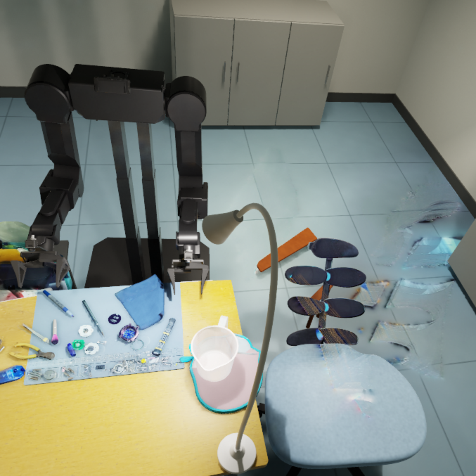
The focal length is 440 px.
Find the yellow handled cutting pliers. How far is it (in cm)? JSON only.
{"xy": [41, 354], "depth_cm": 121.6}
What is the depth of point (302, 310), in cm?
191.6
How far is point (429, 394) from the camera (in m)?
2.28
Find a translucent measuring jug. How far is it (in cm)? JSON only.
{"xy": [207, 346], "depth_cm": 127.0}
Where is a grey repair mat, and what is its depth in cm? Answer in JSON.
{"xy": [66, 324], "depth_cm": 129.8}
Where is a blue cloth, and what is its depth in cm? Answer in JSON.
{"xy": [139, 297], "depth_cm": 138.8}
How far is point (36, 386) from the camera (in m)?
1.17
